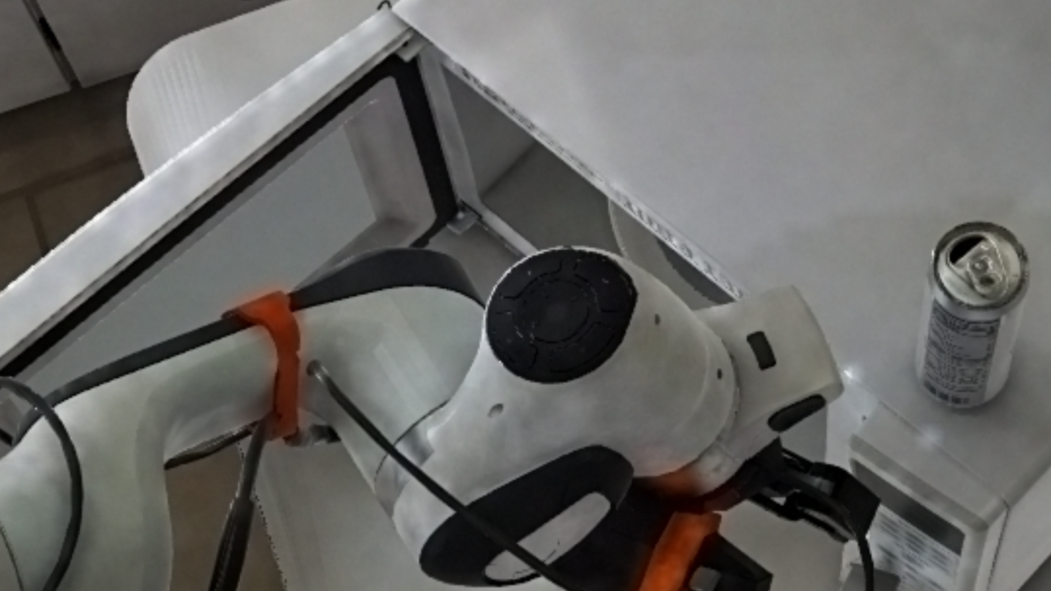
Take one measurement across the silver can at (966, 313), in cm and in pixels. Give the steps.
Real size ≈ 5.5 cm
Edge pixels: (922, 306), (1019, 322)
Size in the image = √((1019 − 922)² + (322 − 306)²) = 98 px
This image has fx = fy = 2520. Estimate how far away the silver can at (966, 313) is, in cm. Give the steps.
Depth = focal length × real size ÷ size in the image = 2520 × 5.5 ÷ 98 = 141.4 cm
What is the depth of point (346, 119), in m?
1.689
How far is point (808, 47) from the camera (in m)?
1.645
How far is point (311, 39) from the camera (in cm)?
202.3
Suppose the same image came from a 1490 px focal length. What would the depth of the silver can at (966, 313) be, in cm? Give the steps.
Depth = focal length × real size ÷ size in the image = 1490 × 5.5 ÷ 98 = 83.6 cm
